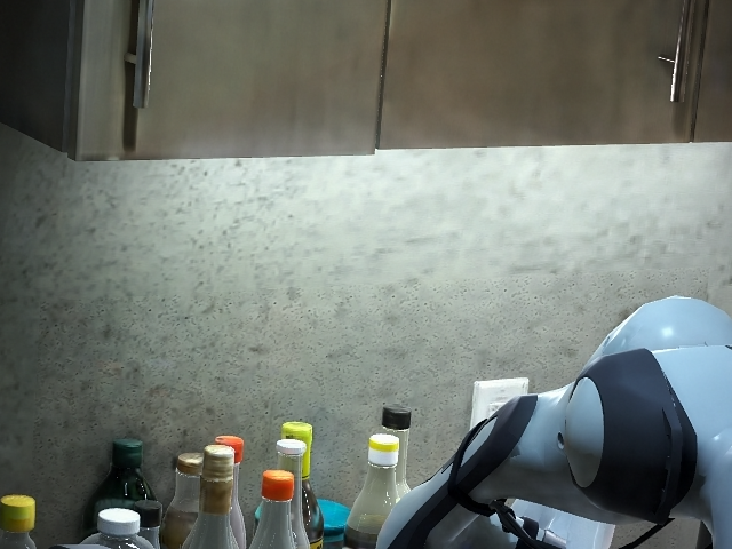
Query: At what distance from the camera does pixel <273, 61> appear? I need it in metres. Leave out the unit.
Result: 2.16
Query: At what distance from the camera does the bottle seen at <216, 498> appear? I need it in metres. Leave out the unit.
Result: 2.30
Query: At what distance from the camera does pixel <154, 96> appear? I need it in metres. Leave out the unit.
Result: 2.11
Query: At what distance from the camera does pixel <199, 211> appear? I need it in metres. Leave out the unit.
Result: 2.48
